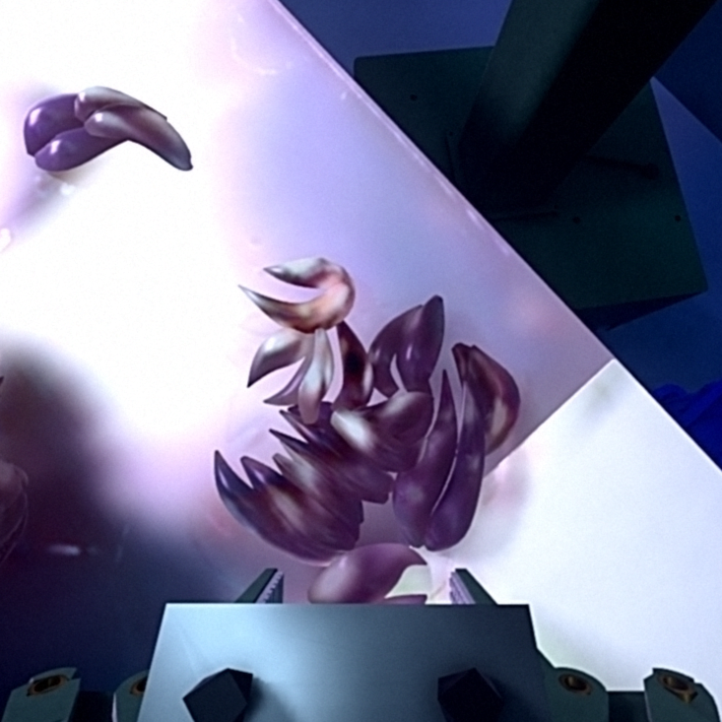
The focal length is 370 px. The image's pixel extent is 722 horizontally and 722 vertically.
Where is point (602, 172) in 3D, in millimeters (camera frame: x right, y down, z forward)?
(453, -346, 697)

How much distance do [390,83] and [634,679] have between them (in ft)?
2.857

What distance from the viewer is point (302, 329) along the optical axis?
167 mm

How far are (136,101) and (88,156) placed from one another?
34mm

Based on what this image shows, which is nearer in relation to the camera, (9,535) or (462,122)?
(9,535)

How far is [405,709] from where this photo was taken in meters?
0.023

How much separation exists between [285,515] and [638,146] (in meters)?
0.921

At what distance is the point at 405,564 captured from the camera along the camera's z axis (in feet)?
0.493

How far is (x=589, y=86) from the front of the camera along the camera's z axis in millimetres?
435

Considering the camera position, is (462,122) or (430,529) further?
(462,122)

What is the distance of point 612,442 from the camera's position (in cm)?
16.7

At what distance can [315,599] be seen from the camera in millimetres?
150

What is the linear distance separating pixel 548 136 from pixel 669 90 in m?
1.050

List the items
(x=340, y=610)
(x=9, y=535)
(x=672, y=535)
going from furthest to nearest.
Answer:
(x=672, y=535), (x=9, y=535), (x=340, y=610)

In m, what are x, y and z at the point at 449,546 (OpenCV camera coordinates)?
(0.038, 0.080, 0.152)

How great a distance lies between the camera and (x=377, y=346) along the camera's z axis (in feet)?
0.548

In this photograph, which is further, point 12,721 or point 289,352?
point 289,352

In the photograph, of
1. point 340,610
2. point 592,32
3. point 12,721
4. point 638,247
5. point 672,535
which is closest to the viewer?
point 340,610

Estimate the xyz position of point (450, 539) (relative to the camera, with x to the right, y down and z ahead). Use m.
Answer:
(0.038, 0.075, 0.150)

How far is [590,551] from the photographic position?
158 millimetres

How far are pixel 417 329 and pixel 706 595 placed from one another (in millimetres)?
176

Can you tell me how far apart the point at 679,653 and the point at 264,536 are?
0.612 ft

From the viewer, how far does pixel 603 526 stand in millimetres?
160
